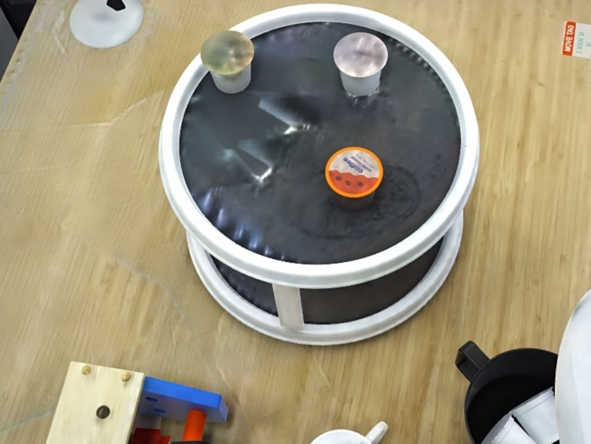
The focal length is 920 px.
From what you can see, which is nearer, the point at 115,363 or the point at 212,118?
the point at 212,118

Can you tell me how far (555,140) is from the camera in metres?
1.068

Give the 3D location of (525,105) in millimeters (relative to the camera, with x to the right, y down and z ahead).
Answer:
(274, -139, 1091)

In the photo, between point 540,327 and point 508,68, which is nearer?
point 540,327

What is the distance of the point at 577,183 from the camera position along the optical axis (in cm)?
104.2

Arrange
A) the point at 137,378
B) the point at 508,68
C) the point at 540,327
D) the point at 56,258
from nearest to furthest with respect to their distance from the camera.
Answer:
1. the point at 137,378
2. the point at 540,327
3. the point at 56,258
4. the point at 508,68

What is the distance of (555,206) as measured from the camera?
103.1cm

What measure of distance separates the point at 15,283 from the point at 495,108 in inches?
23.06

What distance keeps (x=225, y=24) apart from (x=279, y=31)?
0.803 ft

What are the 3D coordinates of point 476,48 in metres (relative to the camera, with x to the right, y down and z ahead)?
(0.223, -0.214, 1.130)

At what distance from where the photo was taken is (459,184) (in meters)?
0.838

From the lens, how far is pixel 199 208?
0.856m

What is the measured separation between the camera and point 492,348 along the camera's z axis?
96.4cm

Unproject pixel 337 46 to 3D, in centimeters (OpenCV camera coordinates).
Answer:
(4.0, -16.6, 87.5)

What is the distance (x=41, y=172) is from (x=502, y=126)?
542 millimetres

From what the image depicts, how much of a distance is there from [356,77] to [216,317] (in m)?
0.307

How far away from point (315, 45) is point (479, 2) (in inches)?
12.94

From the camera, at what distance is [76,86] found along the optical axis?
1136mm

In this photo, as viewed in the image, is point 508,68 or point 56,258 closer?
point 56,258

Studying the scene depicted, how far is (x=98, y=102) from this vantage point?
3.689 feet

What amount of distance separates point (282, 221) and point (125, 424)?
0.752 ft

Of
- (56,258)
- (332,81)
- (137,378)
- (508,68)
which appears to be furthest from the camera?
(508,68)

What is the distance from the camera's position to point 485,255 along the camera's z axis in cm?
101.0
